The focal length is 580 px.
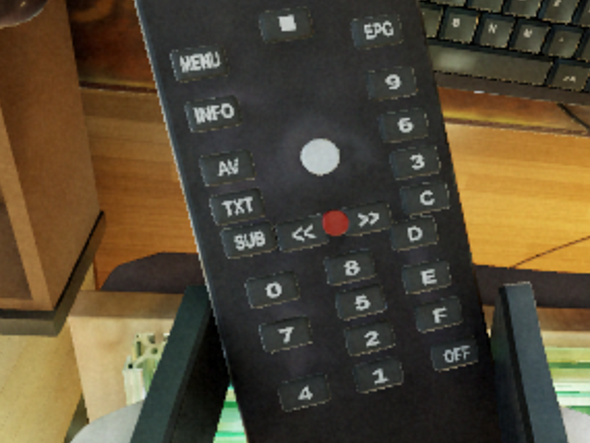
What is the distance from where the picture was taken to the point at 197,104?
0.109 metres

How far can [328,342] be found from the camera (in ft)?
0.387

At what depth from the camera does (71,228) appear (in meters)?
0.346

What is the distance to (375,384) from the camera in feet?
0.388

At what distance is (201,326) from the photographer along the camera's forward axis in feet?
0.381

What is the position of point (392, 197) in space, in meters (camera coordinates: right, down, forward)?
(0.020, -0.005, 0.113)

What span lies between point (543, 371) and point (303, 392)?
46 mm

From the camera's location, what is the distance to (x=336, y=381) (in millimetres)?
119

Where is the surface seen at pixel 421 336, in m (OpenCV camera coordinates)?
(0.026, 0.023, 0.118)

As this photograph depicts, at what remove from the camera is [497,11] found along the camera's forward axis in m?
0.266

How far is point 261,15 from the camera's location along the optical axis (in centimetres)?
10.6

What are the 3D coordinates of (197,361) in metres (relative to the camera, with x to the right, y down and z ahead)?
(-0.016, 0.024, 0.112)

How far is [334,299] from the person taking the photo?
0.117m
